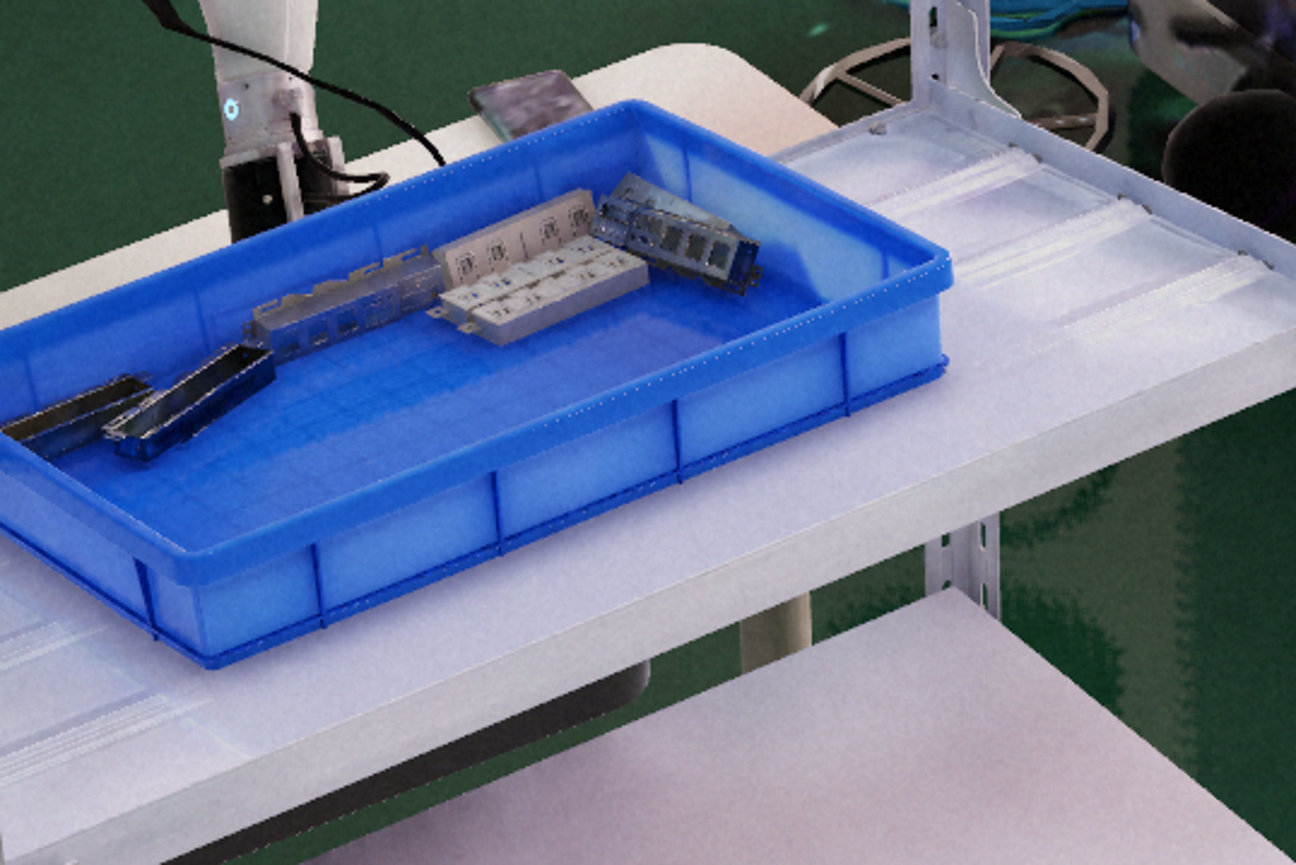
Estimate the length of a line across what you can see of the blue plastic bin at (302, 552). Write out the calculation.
Real size ≈ 55.8 cm
Edges: (7, 538), (876, 212)
Size in the image = √((876 − 7)² + (538 − 212)²) = 928 px
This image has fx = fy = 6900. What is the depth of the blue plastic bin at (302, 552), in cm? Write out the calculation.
Depth = focal length × real size / size in the image = 6900 × 55.8 / 928 = 414.9 cm
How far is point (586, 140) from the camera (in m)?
4.286
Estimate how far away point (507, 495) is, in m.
3.922
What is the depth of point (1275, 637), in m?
5.570
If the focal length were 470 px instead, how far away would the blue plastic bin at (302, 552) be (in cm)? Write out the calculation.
Depth = focal length × real size / size in the image = 470 × 55.8 / 928 = 28.3 cm
